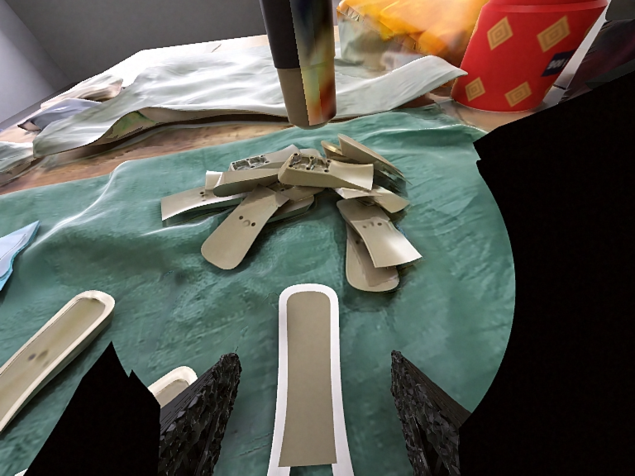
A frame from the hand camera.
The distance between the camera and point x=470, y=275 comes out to 0.204 m.
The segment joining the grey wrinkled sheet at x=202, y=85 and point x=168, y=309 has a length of 0.701 m.
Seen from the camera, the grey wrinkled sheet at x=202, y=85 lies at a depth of 0.623 m.
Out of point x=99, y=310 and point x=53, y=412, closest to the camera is point x=53, y=412.
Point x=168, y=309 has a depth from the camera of 0.203 m.
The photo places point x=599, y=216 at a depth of 0.011 m.
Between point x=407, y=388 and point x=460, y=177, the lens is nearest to point x=407, y=388.
